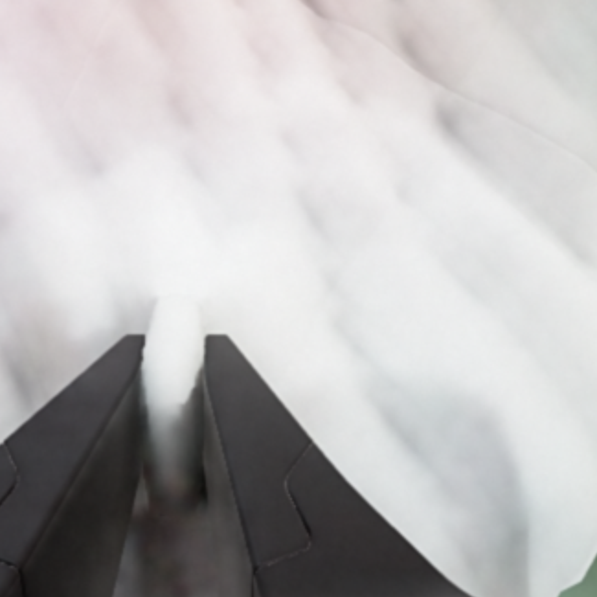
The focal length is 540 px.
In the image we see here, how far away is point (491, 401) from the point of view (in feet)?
0.390

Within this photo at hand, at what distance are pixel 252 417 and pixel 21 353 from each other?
0.075 m

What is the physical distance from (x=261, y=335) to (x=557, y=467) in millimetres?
62

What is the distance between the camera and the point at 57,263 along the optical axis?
0.387 feet

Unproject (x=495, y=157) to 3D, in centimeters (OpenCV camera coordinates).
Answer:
(5.2, -4.0, 15.4)

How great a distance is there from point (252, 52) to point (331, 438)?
0.322 feet

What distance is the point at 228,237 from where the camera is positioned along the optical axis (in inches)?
4.88

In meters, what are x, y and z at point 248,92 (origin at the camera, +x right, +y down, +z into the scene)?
(-0.013, -0.053, 0.132)

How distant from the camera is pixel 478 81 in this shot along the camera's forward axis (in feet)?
0.497

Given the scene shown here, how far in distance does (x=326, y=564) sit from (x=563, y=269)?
102 millimetres

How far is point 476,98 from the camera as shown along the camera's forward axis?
0.501ft

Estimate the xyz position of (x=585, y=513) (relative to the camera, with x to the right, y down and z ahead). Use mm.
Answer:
(54, 40, 126)

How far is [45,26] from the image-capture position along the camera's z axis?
0.468 ft

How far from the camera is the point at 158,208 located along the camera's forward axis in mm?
124

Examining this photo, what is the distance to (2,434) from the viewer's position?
0.373ft

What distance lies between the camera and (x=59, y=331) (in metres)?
0.113

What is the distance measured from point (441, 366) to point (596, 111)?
0.097 m
